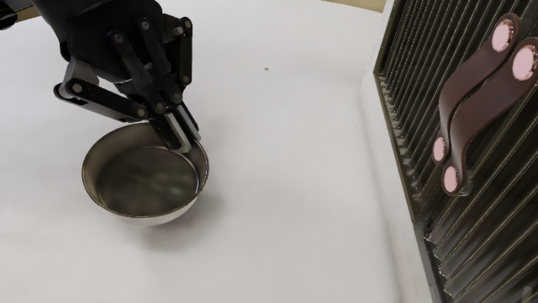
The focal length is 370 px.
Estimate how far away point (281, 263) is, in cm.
29.1
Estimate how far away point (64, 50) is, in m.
0.257
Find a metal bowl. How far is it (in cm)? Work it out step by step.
Position in the image: (166, 178)
Edge pixels: (86, 154), (198, 195)
Span in the image = √((198 - 86)² + (195 - 154)²) = 119 px
True span ≈ 9.2 cm
Depth = focal length · true span / span in the image = 370 · 9.2 / 119 = 28.6 cm
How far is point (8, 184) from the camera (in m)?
0.328
